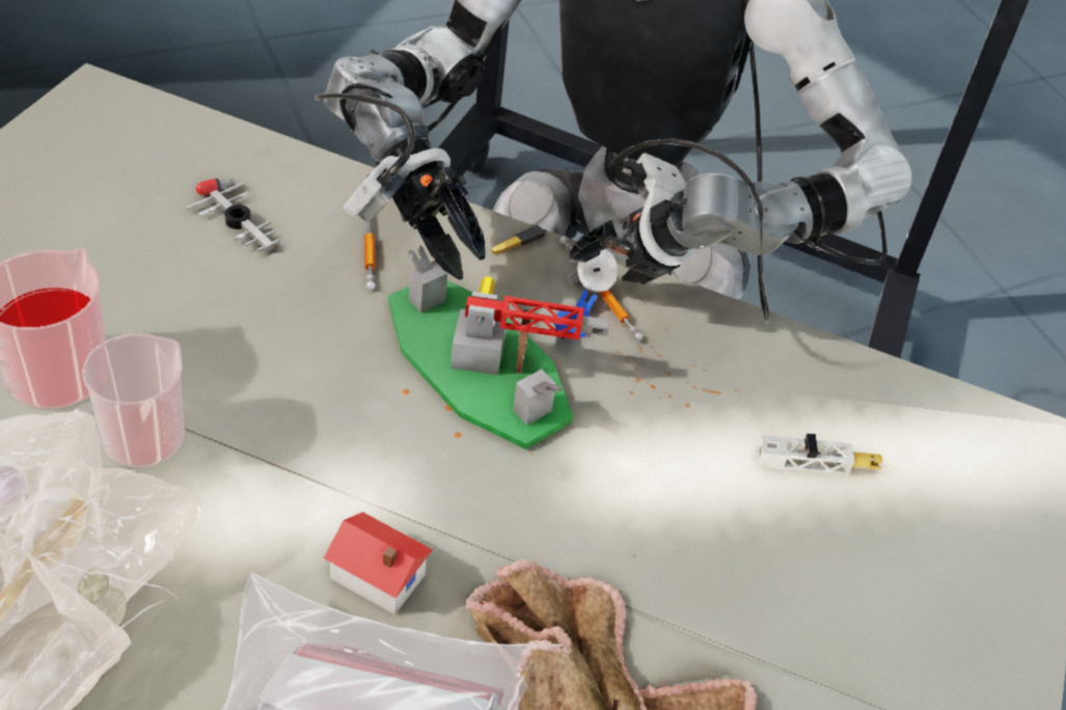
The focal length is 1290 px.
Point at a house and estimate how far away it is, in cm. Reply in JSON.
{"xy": [381, 560], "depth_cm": 104.2}
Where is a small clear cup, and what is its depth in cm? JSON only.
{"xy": [141, 397], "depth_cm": 115.5}
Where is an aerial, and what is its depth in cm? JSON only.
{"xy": [265, 241], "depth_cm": 133.0}
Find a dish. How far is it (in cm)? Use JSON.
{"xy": [605, 276], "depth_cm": 136.0}
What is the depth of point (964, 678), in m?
1.10
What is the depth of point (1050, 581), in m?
1.19
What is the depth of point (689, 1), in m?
1.30
